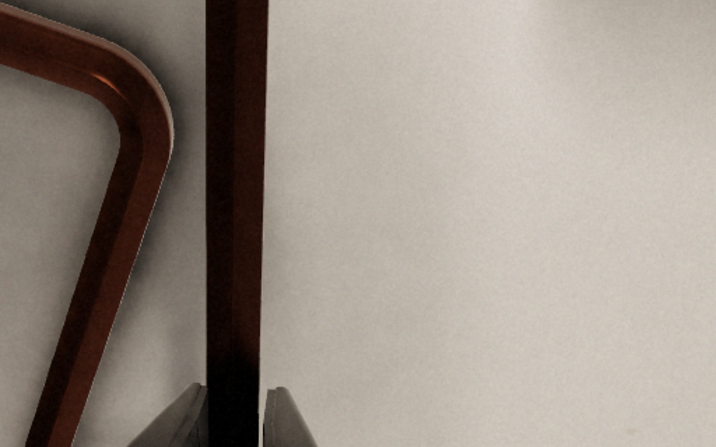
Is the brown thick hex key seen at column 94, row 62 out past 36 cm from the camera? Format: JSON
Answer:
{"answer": false}
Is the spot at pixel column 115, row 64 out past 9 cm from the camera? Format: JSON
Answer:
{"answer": true}
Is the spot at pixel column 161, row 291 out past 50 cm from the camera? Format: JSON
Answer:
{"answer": false}
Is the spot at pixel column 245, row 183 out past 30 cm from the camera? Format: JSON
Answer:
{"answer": false}
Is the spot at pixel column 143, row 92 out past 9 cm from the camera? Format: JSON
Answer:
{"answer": true}
